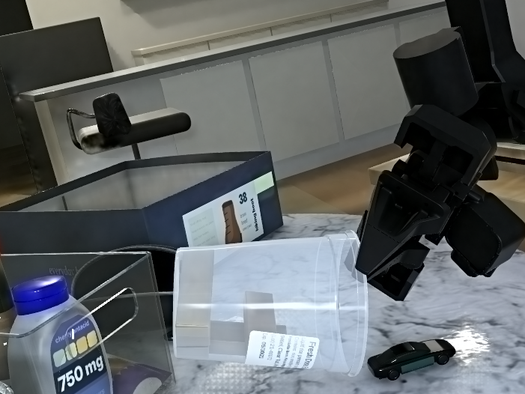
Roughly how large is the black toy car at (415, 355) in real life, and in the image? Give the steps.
Actual size ≈ 7.3 cm
Opposite edges: (370, 370), (451, 344)
Size in pixels = √((451 - 370)² + (370 - 344)²) = 85 px
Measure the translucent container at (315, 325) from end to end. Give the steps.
Actual size ≈ 13.9 cm
Opposite edges: (173, 303), (367, 303)
Size in pixels = 367 - 173 = 194 px
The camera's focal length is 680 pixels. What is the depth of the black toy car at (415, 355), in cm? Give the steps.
Depth = focal length · actual size / size in pixels = 680 · 7.3 / 85 = 58.4 cm
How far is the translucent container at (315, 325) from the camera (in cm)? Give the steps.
Depth = focal length · actual size / size in pixels = 680 · 13.9 / 194 = 48.7 cm
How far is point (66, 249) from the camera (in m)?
0.868
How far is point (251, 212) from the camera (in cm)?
93.9
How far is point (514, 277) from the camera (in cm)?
68.7
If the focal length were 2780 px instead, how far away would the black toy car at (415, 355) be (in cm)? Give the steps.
Depth = focal length · actual size / size in pixels = 2780 · 7.3 / 85 = 238.8 cm
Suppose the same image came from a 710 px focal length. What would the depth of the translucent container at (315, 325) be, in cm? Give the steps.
Depth = focal length · actual size / size in pixels = 710 · 13.9 / 194 = 50.9 cm
